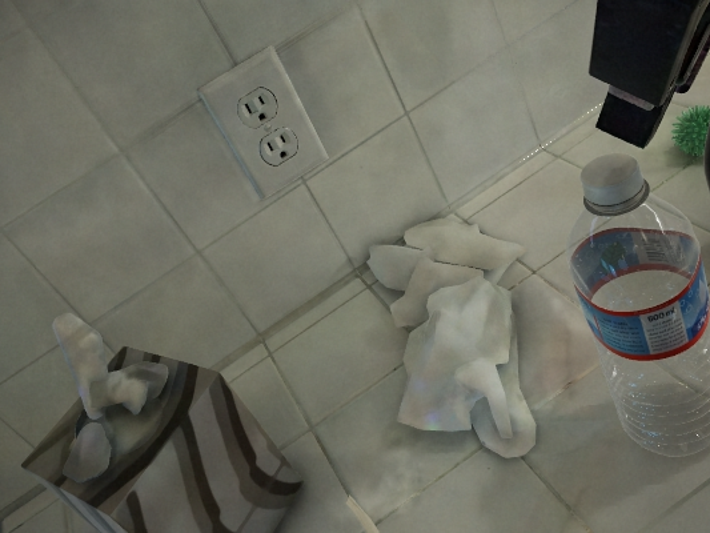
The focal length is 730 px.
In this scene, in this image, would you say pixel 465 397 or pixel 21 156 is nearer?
pixel 465 397

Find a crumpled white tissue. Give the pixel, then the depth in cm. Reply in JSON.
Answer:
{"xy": [477, 357], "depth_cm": 53.5}

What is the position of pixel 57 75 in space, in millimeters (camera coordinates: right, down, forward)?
(-218, -140, 532)

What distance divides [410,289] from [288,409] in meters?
0.144

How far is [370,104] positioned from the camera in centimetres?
64.3

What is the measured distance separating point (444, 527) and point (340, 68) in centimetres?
37.0

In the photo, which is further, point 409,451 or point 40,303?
point 40,303

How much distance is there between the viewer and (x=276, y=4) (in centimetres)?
57.3

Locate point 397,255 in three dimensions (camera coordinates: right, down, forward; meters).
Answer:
(0.038, -0.010, 0.660)

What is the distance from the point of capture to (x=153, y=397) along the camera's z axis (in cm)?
48.1

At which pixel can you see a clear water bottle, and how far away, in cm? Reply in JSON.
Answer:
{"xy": [654, 263], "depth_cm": 35.1}

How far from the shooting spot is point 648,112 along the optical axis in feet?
0.917

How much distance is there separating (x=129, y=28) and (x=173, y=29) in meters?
0.032

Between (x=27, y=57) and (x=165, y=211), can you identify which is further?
(x=165, y=211)

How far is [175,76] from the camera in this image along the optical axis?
56.6 centimetres

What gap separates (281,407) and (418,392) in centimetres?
14.7

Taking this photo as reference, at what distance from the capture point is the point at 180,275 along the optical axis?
64.2 cm

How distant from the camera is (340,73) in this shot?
0.620 metres

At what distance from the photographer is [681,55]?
22.3 centimetres
